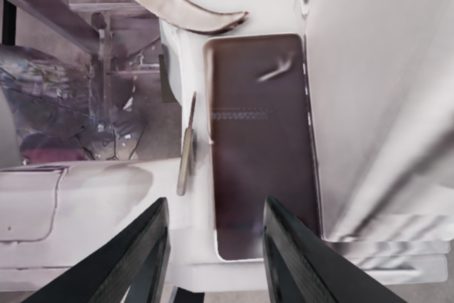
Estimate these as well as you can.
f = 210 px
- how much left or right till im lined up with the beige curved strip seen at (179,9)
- Left 2.7 cm
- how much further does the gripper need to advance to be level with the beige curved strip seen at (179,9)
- Approx. 11.5 cm
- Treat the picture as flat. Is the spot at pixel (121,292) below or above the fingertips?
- Below
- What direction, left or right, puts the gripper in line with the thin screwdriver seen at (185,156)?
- Left
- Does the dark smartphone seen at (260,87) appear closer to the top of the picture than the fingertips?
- Yes
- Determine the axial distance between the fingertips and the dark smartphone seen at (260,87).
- Approx. 8.0 cm
